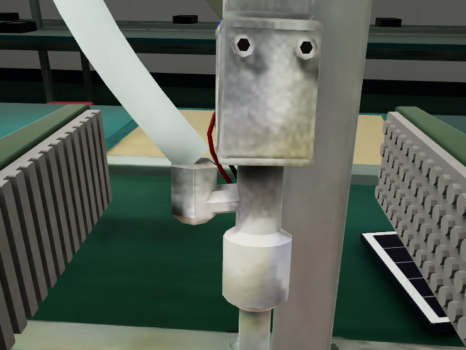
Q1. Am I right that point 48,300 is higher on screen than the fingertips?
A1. No.

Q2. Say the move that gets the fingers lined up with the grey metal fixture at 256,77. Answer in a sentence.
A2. Getting the TCP in line with the grey metal fixture at 256,77 takes 0.4 centimetres to the right and 1.1 centimetres up.

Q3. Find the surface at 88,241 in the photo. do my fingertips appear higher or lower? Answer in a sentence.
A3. The fingertips are higher in the photo.

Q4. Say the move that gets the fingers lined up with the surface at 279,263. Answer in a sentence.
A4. Getting the TCP in line with the surface at 279,263 takes 1.2 centimetres to the right and 5.4 centimetres down.

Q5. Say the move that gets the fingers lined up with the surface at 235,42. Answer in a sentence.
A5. Getting the TCP in line with the surface at 235,42 takes 0.3 centimetres to the left and 2.2 centimetres up.

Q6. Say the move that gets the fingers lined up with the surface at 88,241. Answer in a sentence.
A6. Getting the TCP in line with the surface at 88,241 takes 16.6 centimetres to the left and 19.4 centimetres down.

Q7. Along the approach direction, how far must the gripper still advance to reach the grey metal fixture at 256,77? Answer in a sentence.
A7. Projected onto the approach axis, the distance from the fingertips to the grey metal fixture at 256,77 comes to 4.1 centimetres.

